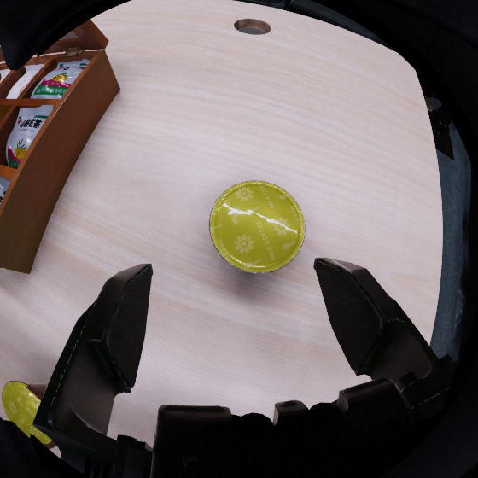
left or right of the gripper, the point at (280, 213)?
Right.
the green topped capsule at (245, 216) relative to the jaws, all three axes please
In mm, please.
7 mm to the right; 11 mm up; 32 mm forward.
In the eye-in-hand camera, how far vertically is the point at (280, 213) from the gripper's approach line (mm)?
12 mm up.
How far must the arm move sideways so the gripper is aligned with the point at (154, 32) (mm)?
87 mm to the left.
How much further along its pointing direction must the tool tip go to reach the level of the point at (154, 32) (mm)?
240 mm.
